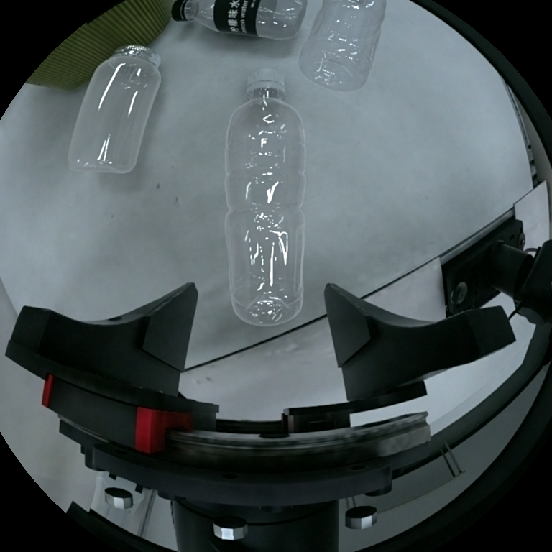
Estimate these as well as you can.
Query: What's the range from the camera to the point at (162, 369)?
Result: 95 mm.
Query: Depth-wise, how much farther is the point at (447, 152) than the clear plastic bottle @ (269, 144)?
Result: 50 mm.
Query: Depth estimate for the point at (348, 208), please.
Result: 200 mm.
